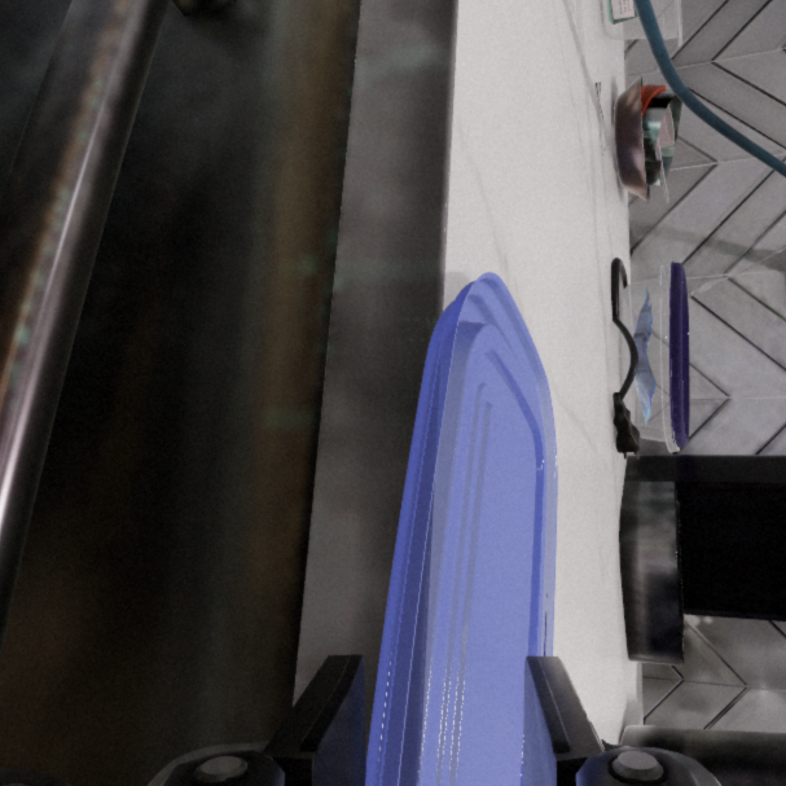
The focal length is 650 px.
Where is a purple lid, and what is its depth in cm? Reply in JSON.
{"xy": [681, 393], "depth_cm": 54.9}
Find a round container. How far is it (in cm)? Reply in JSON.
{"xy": [637, 176], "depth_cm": 65.7}
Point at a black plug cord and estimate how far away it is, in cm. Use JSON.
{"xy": [626, 429], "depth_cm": 51.7}
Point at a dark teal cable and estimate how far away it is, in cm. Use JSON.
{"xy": [684, 93], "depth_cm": 44.5}
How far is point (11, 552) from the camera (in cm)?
14.6
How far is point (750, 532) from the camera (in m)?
0.60
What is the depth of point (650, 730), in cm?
47.6
